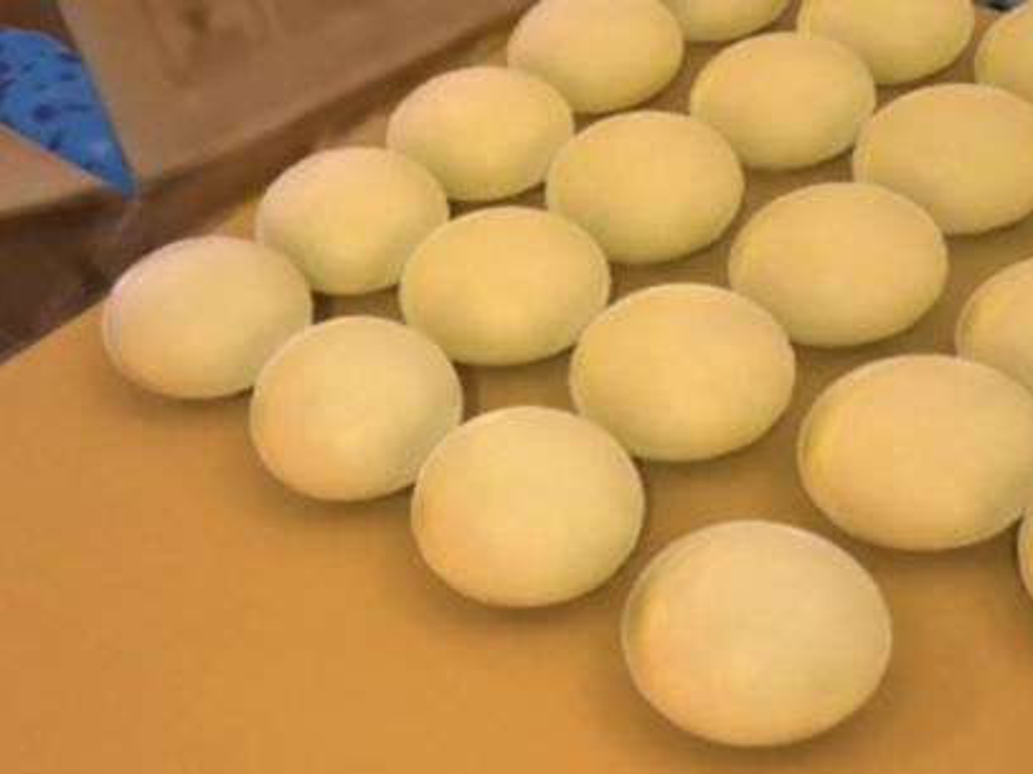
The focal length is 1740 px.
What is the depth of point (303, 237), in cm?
44.4
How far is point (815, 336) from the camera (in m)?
0.414
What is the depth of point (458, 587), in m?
0.358
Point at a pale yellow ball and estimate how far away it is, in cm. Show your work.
Pixel: (717, 668)
Edge pixels: (622, 633), (890, 633)
Size in pixels = 890 - 622 = 268 px
True size: about 4.9 cm
Depth = focal length * true size / size in pixels = 1740 * 4.9 / 268 = 31.8 cm
